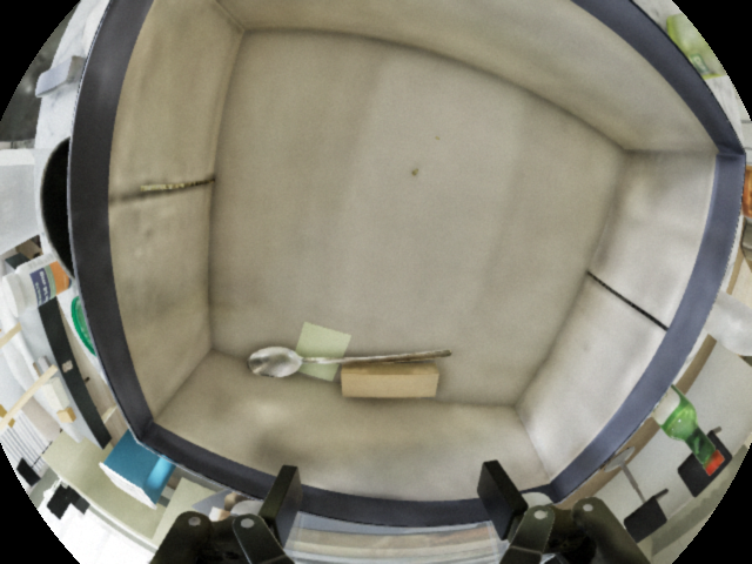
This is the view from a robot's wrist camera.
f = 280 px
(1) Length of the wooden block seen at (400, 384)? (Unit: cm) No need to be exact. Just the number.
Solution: 7
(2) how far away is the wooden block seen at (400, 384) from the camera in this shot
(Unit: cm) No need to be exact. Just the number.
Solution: 21
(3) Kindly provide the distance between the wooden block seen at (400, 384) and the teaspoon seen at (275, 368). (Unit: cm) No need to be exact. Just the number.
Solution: 10
